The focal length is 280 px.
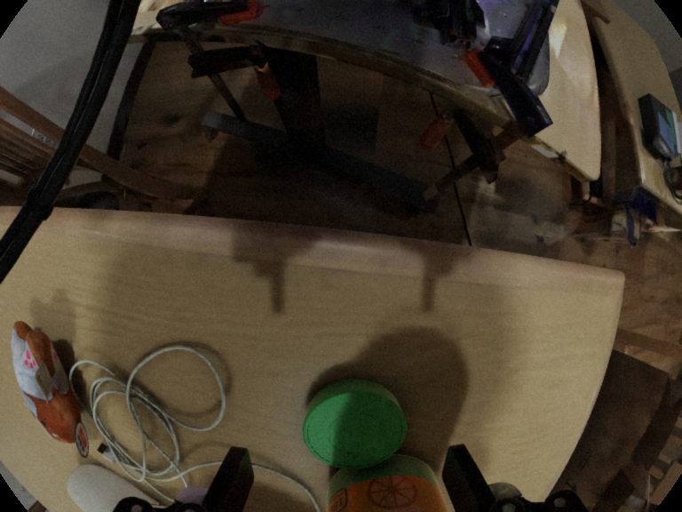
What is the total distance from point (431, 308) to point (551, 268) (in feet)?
0.368

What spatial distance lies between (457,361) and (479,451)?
102mm

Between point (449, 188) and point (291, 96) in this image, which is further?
point (449, 188)

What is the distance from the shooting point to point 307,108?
0.473 metres

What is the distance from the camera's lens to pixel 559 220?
0.949 m

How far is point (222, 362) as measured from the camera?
0.176 metres

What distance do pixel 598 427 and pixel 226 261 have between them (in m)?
0.442

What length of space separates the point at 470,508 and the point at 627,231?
49.43 inches

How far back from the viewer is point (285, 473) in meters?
0.179

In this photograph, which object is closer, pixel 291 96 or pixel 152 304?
pixel 152 304

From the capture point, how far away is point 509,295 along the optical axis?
17.7 cm

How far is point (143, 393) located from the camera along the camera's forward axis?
17.2 centimetres

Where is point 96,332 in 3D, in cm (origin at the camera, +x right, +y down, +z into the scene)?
(-21.8, 6.8, 17.4)

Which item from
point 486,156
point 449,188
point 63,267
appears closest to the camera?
point 63,267

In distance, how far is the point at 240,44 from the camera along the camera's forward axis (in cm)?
91.2

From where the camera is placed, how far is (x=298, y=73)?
1.163ft

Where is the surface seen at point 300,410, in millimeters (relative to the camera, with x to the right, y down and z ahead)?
(-29, 110, 177)
